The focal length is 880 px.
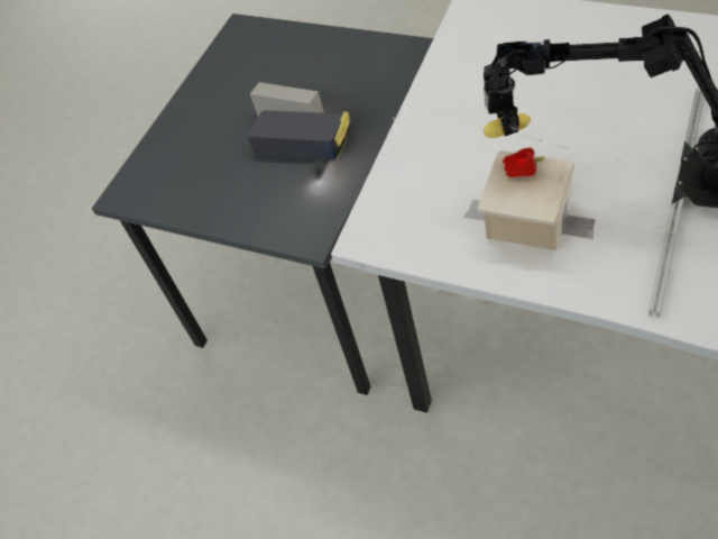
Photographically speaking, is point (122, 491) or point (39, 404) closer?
point (122, 491)

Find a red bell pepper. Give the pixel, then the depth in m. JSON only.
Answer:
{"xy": [524, 157], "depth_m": 1.656}

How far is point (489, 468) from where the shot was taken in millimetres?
2222

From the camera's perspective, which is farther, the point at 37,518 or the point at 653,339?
the point at 37,518

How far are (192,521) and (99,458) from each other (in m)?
0.353

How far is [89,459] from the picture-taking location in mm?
2443

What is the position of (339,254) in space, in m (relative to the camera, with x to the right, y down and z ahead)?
(-0.040, -0.031, 1.790)

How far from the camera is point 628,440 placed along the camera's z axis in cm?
220.2

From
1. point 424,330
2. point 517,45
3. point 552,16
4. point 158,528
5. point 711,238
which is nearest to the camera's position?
point 517,45

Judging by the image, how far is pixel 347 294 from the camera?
2.628 meters

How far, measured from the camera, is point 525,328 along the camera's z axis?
2450 mm

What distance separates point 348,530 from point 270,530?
0.199m

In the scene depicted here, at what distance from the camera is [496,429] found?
7.490 feet

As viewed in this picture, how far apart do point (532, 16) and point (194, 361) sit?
1.333 m

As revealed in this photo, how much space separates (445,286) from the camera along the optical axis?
1.709 meters

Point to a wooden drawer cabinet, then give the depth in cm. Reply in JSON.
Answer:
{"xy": [542, 211], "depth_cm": 162.9}

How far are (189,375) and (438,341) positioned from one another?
2.376 ft

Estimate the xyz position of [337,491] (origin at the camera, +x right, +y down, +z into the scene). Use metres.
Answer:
(-0.056, 0.566, 2.258)

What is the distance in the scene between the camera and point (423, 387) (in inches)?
88.96
